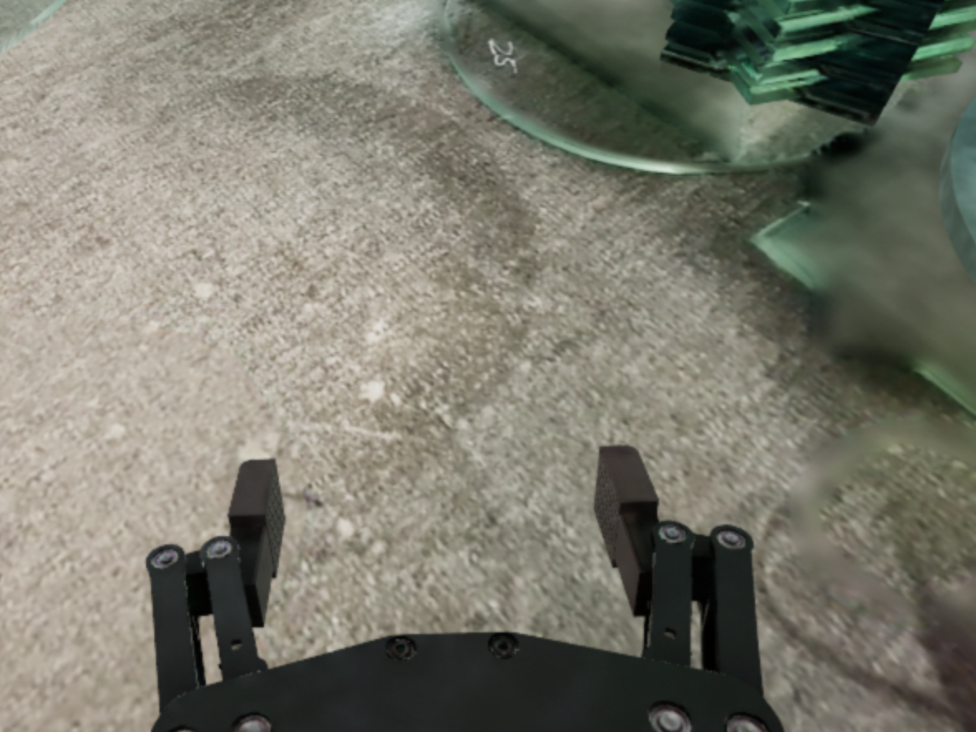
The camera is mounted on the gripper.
- What left-right shift would put the TCP in line with pixel (867, 87) in cm?
= right by 17.8
- What's the planar correction from the current tool axis to pixel (751, 100) in cm?
= right by 13.7; up by 3.9
- Align with pixel (930, 35): left or right?
= right
- In the gripper's own coordinates, how far up or down is pixel (930, 35) from its approach axis in cm?
= up by 6.3
- Is pixel (930, 35) beyond where the jaws end up after a 30 centimeters advance along their pointing direction? Answer yes or no.
= no
